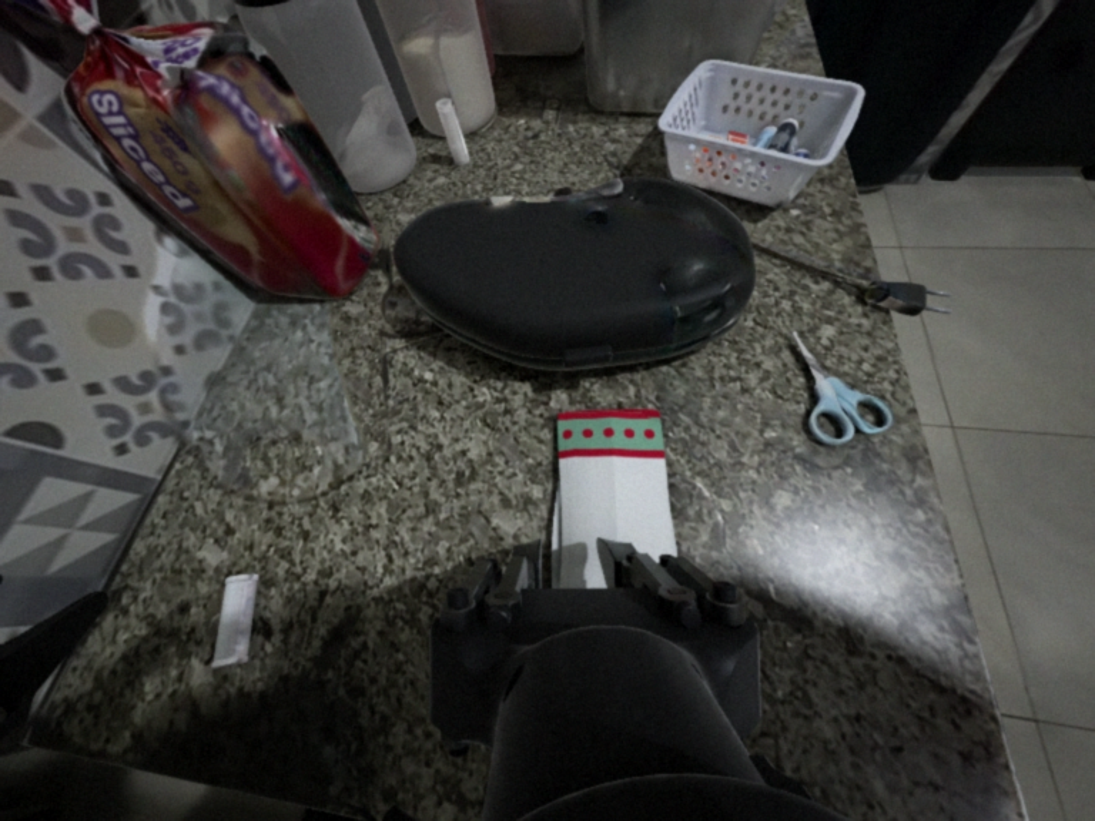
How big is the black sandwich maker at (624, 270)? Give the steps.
Real size: about 24.0 cm
Opposite edges: (414, 301), (752, 252)
Apparent size = sqrt((752 - 414)^2 + (301 - 252)^2) = 342 px
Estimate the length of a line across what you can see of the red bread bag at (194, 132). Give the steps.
Real size: about 13.2 cm
Opposite edges: (142, 190), (267, 51)
Apparent size = sqrt((267 - 142)^2 + (190 - 51)^2) = 187 px
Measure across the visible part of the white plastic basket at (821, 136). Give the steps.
Real size: about 15.1 cm
Opposite edges: (667, 105), (839, 152)
Apparent size = sqrt((839 - 667)^2 + (152 - 105)^2) = 178 px
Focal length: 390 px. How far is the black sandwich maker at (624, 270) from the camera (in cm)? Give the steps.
Distance from the camera = focal length * real size / apparent size = 390 * 24.0 / 342 = 27.4 cm
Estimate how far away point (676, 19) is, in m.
0.366
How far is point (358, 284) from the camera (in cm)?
38.1
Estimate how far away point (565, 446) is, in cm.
28.1
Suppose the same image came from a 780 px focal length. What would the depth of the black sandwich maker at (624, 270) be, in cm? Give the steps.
Distance from the camera = focal length * real size / apparent size = 780 * 24.0 / 342 = 54.7 cm
